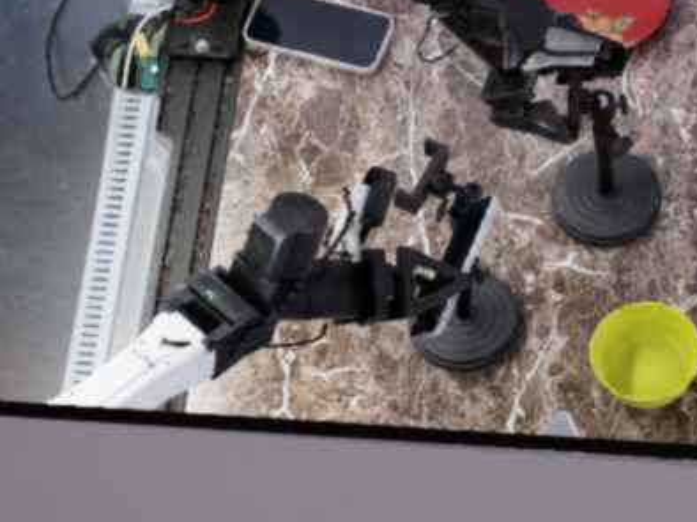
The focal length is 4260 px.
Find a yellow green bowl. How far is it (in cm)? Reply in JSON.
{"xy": [651, 347], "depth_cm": 432.0}
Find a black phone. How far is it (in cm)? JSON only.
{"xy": [457, 253], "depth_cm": 403.6}
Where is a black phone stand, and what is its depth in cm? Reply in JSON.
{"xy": [612, 204], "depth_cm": 439.3}
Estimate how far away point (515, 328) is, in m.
4.33
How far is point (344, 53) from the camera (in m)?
4.51
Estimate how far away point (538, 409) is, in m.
4.29
